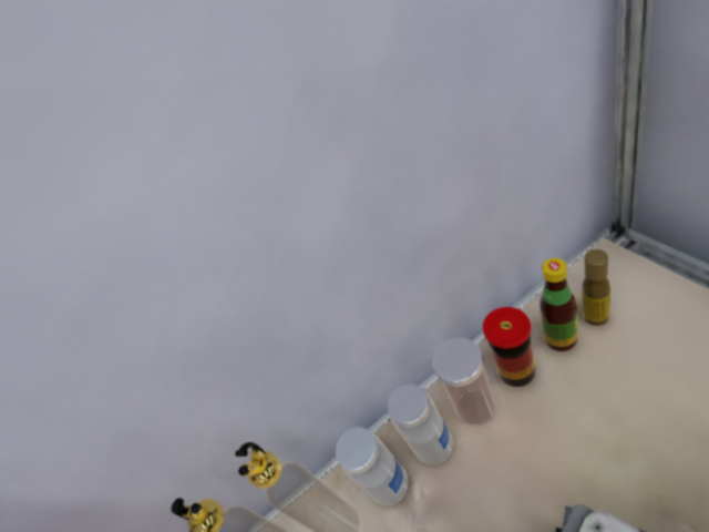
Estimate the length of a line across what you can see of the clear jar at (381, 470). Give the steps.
Physical span ≈ 5.9 cm
Endpoints: (364, 489), (394, 457)
Span in the image = √((394 - 364)² + (489 - 457)²) = 44 px
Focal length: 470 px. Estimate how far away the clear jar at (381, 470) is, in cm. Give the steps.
Distance = focal length × physical span / span in the image = 470 × 5.9 / 44 = 63.0 cm
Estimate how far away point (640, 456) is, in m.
0.622
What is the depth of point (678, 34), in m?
0.615
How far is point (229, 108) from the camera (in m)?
0.433
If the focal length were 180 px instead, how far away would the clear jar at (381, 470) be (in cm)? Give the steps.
Distance = focal length × physical span / span in the image = 180 × 5.9 / 44 = 24.1 cm
